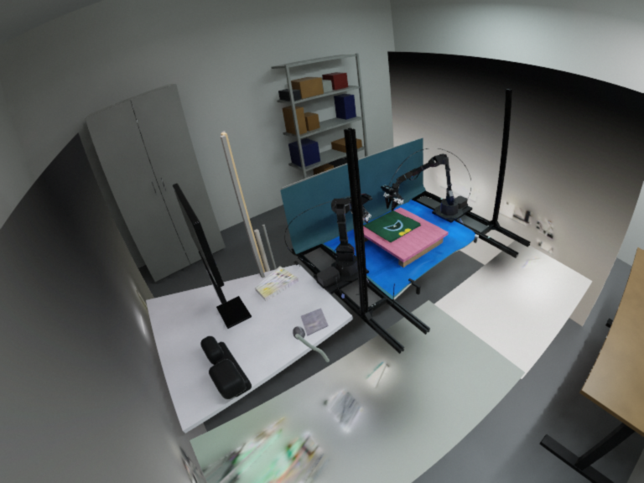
the board at [414, 247] distance from viewpoint = 6.3 feet
the point at [241, 365] depth from viewpoint = 4.9 feet
point-to-point distance the point at [514, 236]–the board at [414, 247] = 2.5 feet
the point at [197, 310] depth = 6.0 feet
distance between the point at [421, 284] and the point at [241, 365] = 6.1 feet
larger camera distance the point at [599, 400] or the point at [514, 236] = the point at [514, 236]
